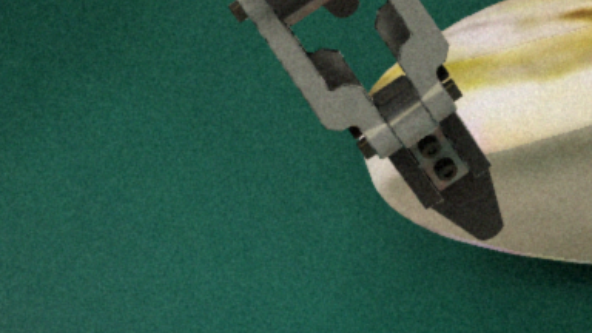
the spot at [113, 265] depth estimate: 42 inches
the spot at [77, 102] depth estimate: 42 inches
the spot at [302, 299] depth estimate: 41 inches
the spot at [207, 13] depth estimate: 43 inches
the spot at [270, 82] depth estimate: 42 inches
